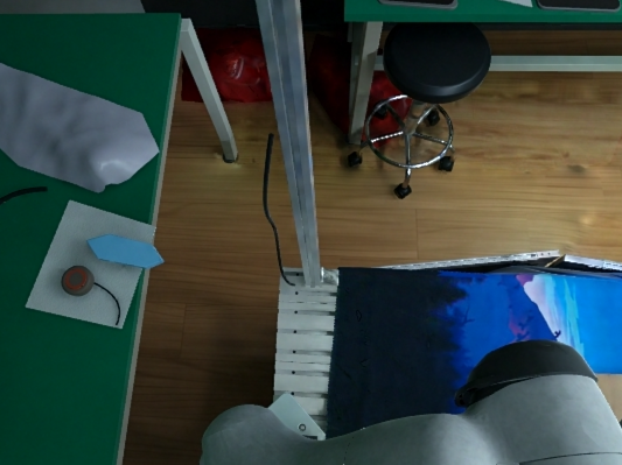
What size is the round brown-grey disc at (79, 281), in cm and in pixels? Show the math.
True size: about 6.5 cm
Edge pixels: (63, 273), (92, 288)
Size in pixels = sqrt((92 - 63)^2 + (288 - 273)^2) = 33 px
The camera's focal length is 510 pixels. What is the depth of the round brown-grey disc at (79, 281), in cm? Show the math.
Distance from the camera = focal length * true size / size in pixels = 510 * 6.5 / 33 = 100.5 cm
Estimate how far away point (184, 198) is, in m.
1.983
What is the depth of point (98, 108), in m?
1.222
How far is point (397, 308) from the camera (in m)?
1.034
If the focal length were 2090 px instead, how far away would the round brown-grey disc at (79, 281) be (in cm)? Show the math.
Distance from the camera = focal length * true size / size in pixels = 2090 * 6.5 / 33 = 411.7 cm
